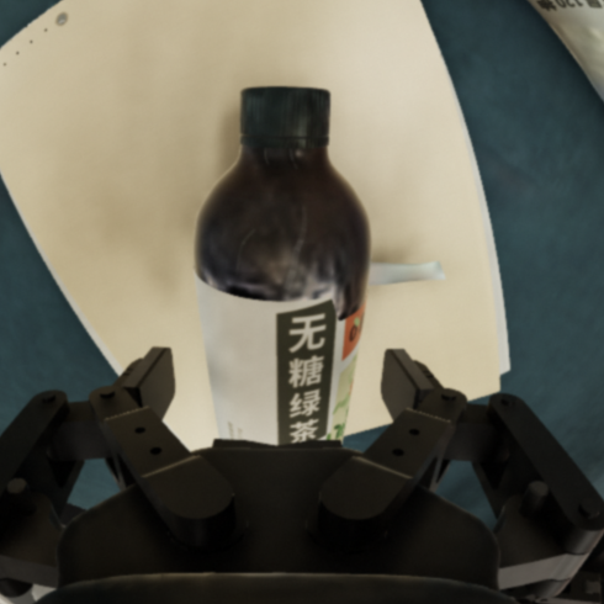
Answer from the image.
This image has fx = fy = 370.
[request] Robot, how far are your fingertips from the spot at pixel (563, 208) in cm?
[reply] 17.6 centimeters
[request] Up or down relative to the camera picture to get the arm pointing at the spot at pixel (70, 396)?
[reply] down
[request] How far to the side of the end effector does the spot at pixel (70, 396) lie in cm?
[reply] left by 15.0 centimeters
[request] Please say distance from gripper finger tip until the spot at pixel (428, 349). (in cm)
[reply] 9.7 centimeters
